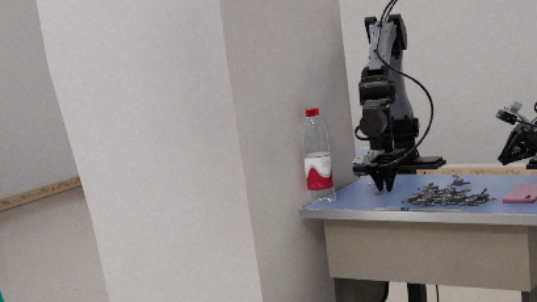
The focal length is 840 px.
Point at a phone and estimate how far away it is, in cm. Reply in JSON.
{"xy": [523, 196], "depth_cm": 183.9}
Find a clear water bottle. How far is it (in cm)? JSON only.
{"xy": [317, 179], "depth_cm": 202.3}
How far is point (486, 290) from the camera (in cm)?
354.3
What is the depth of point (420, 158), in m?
2.405
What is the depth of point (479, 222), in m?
1.777
